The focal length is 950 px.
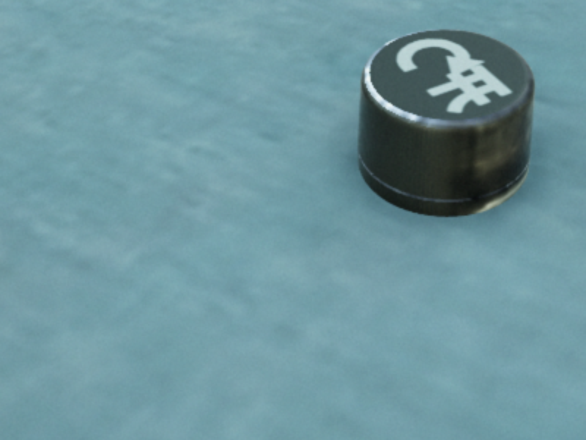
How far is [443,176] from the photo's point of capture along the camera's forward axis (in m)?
0.153

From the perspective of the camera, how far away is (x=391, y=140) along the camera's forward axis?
153 millimetres

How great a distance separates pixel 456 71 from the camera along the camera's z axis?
6.19 inches

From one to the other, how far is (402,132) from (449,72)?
1.5 cm

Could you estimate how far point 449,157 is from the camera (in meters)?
0.151

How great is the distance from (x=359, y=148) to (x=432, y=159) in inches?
0.70

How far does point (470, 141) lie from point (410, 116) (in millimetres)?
10

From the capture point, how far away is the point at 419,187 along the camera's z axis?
156mm

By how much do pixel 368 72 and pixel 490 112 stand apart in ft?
0.073

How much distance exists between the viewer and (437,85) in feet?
0.507

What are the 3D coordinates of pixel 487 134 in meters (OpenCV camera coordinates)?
(0.031, -0.014, 0.149)

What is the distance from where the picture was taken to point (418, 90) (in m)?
0.154

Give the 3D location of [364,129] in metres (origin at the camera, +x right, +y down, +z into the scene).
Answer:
(0.012, -0.015, 0.160)

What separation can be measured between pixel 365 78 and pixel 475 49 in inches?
0.80

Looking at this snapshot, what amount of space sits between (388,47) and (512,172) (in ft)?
0.099

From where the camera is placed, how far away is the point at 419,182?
15.5cm

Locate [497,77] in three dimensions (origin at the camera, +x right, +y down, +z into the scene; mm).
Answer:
(34, -24, 155)

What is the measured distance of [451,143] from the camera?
0.149 metres
